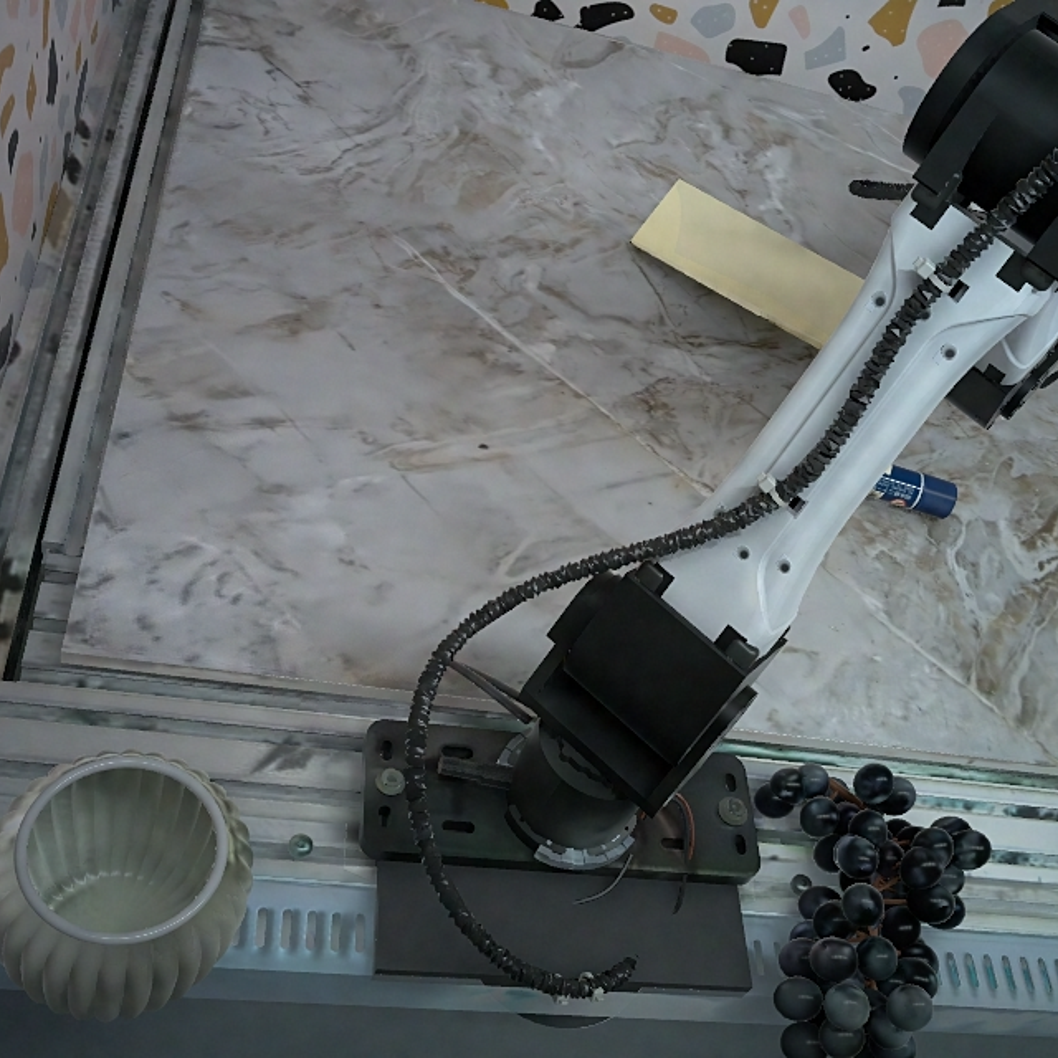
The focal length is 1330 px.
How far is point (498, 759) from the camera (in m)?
0.659
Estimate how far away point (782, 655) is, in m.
0.782
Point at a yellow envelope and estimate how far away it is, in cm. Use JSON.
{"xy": [744, 265], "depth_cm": 101.4}
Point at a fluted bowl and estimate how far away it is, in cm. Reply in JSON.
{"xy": [58, 890], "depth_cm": 56.0}
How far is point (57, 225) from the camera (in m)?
0.874
